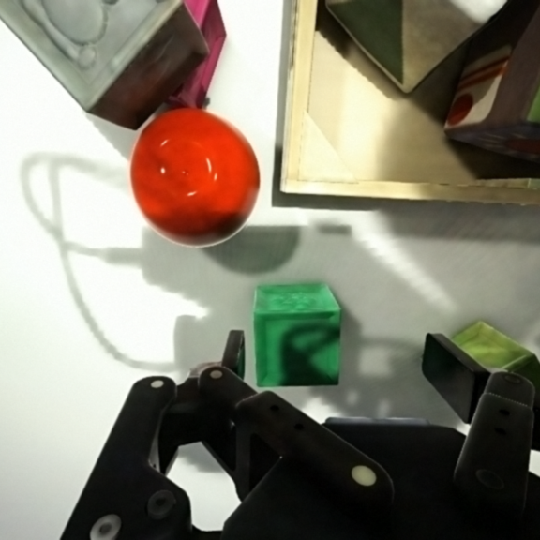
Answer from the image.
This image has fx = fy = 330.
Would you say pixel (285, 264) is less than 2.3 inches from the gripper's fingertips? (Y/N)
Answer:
N
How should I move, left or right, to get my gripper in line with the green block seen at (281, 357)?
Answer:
Looks like left.
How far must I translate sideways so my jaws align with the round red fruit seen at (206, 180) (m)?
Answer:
0.062 metres left, more or less.
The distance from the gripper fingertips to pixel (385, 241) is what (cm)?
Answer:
11.1 centimetres away.
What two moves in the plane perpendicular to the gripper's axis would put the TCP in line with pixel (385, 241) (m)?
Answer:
Move 0.057 metres right and 0.036 metres up.
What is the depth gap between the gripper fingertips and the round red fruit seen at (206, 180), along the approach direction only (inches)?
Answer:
Roughly 0.5 inches.
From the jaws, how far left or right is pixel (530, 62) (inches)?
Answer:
Close to 3.5 inches right.
